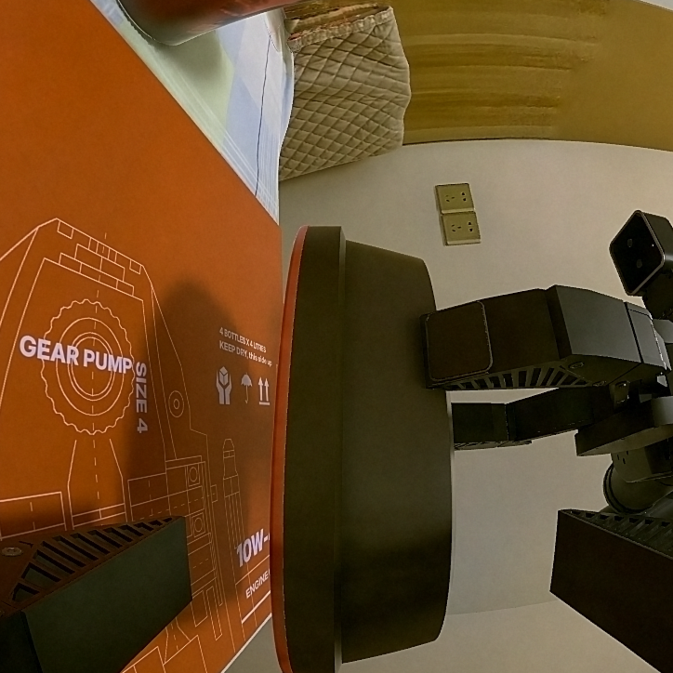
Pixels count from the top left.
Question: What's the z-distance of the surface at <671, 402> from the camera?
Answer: Somewhere near 12.8 cm.

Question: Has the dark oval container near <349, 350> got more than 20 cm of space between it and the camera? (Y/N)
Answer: N

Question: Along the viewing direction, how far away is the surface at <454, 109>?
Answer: Roughly 76.2 cm from the viewpoint.

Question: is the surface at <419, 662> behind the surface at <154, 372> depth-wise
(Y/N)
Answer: Y

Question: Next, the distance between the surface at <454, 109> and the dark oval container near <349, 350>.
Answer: Close to 87.4 cm.

